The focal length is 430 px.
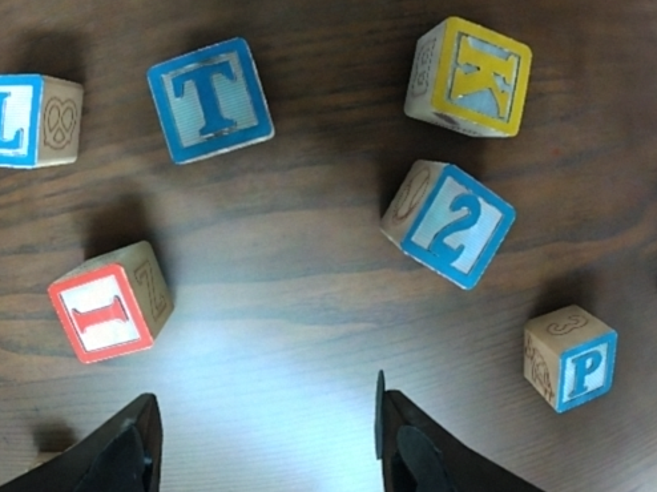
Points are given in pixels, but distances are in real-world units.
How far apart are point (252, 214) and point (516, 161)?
0.104 metres

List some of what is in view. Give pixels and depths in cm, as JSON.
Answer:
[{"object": "number block", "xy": [440, 221], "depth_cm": 12.7}]

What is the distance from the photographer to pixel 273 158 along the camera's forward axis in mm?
147

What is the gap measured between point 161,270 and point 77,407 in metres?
0.084

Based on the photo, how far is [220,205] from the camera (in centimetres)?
14.8

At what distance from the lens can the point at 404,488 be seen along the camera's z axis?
8.1 centimetres

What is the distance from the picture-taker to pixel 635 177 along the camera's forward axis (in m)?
0.163

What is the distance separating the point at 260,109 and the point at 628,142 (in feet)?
0.534

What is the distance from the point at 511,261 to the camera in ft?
0.542

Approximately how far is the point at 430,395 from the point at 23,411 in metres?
0.195

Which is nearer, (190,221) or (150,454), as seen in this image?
(150,454)

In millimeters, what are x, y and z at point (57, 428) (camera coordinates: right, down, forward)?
(-129, 90, 164)

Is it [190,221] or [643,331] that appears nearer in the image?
[190,221]

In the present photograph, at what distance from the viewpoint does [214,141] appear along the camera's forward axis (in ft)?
0.375

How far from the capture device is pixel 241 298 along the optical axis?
0.517ft

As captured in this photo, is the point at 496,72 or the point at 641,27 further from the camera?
the point at 641,27

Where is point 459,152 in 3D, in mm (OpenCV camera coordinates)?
(49, -35, 153)

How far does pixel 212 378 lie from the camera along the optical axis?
0.539 feet
